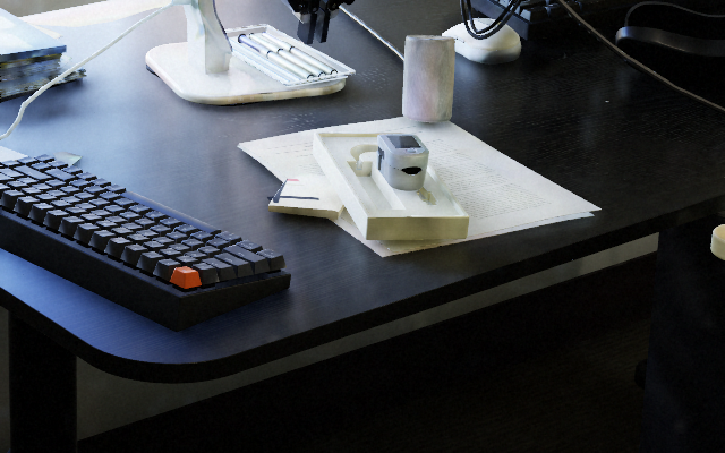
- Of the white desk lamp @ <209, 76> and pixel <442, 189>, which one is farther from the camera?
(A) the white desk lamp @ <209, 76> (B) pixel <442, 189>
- A
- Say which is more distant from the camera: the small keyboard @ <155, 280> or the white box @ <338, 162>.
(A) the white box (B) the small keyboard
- A
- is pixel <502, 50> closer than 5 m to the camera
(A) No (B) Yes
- B
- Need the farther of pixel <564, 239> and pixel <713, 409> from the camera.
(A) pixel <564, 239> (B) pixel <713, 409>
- B
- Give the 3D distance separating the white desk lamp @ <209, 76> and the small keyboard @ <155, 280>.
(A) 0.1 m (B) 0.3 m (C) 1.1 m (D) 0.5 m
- D
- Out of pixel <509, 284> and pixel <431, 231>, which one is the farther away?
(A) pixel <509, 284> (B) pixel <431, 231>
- A
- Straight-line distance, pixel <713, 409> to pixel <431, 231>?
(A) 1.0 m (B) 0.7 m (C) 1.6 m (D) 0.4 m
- A
